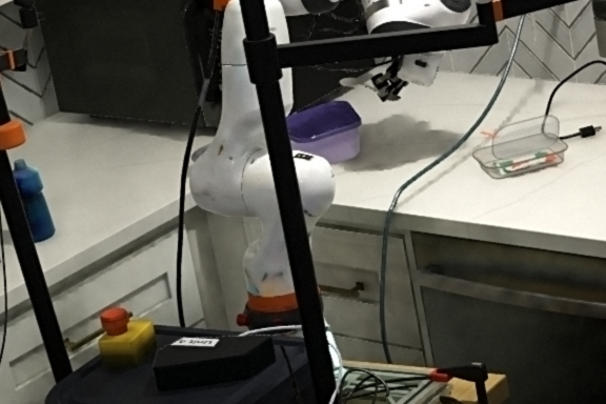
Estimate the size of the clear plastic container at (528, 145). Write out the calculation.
True span ≈ 15.0 cm
Edges: (475, 159), (558, 137)
Span in pixels = sqrt((558 - 475)^2 + (159 - 137)^2) = 86 px
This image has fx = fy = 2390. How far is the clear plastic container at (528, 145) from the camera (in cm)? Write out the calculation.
Depth = focal length * true span / span in pixels = 2390 * 15.0 / 86 = 416.9 cm
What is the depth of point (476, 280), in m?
4.04
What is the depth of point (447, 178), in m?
4.19
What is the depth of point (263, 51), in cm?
336.5
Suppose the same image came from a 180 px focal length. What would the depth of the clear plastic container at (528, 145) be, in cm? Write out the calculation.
Depth = focal length * true span / span in pixels = 180 * 15.0 / 86 = 31.4 cm
